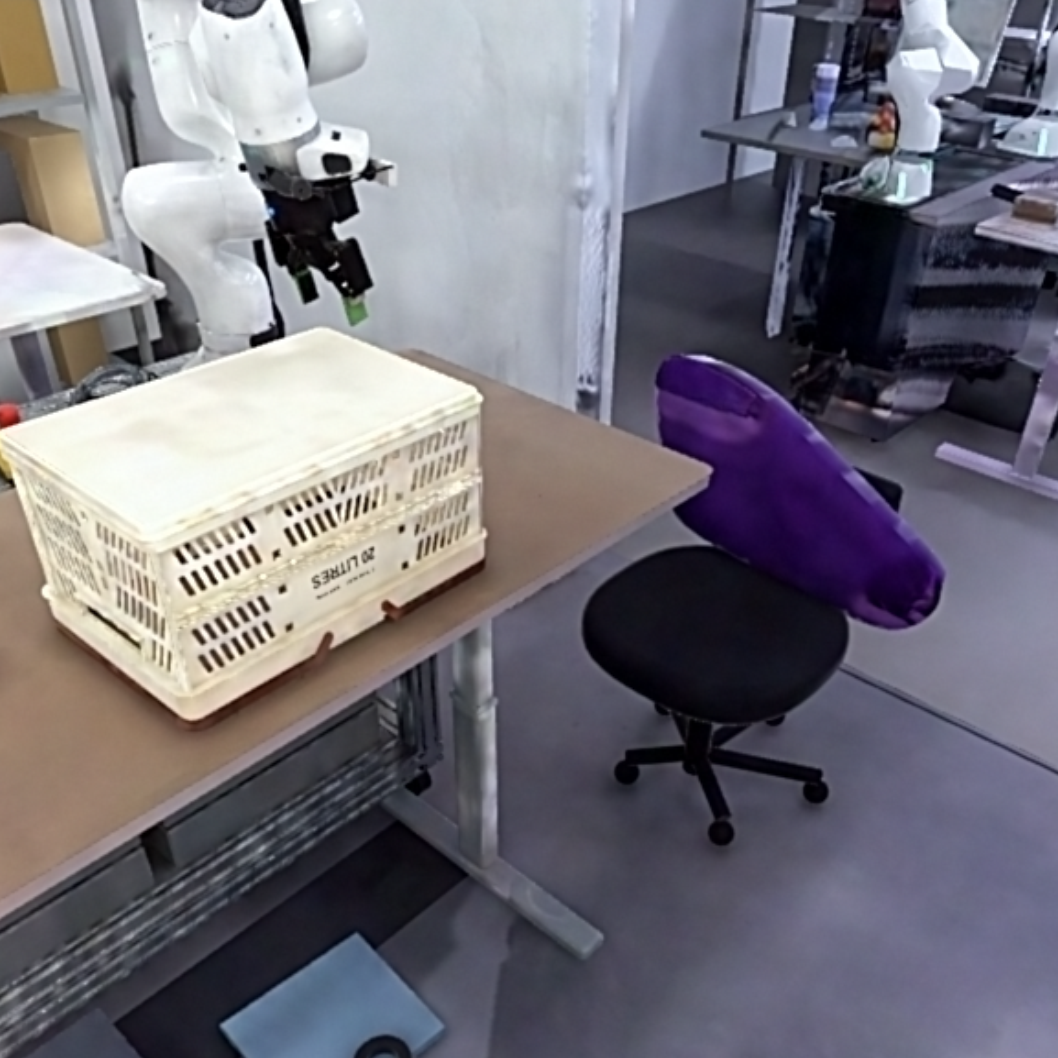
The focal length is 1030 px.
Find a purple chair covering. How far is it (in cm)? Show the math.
Position in the image: (710, 415)
Edges: (654, 382), (901, 628)
Span in the image = √((901 − 654)² + (628 − 382)²) = 349 px
True span ≈ 61.5 cm
Depth = focal length × true span ÷ span in the image = 1030 × 61.5 ÷ 349 = 181.5 cm
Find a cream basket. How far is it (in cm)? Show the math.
Position in the image: (319, 429)
Edges: (47, 598), (480, 457)
Span in the image = √((480 − 47)² + (598 − 457)²) = 455 px
True span ≈ 44.7 cm
Depth = focal length × true span ÷ span in the image = 1030 × 44.7 ÷ 455 = 101.2 cm
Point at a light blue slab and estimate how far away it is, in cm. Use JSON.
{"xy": [347, 1009], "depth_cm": 165.9}
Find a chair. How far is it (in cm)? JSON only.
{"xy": [675, 648], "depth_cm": 172.7}
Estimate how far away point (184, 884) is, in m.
1.702
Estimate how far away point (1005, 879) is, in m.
1.936
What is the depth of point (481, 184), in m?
2.441
